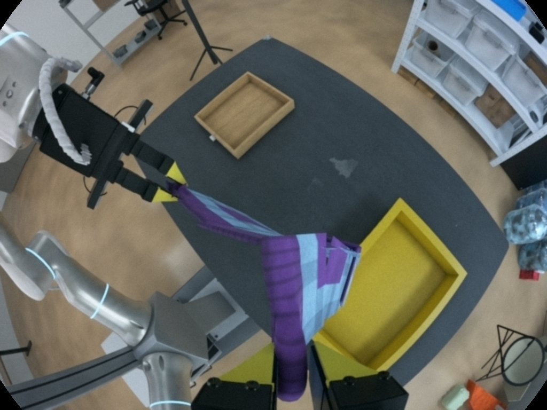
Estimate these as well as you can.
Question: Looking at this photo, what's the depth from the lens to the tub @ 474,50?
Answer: around 740 mm

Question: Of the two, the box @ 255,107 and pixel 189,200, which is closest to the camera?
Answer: pixel 189,200

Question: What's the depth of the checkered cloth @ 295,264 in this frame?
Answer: around 113 mm

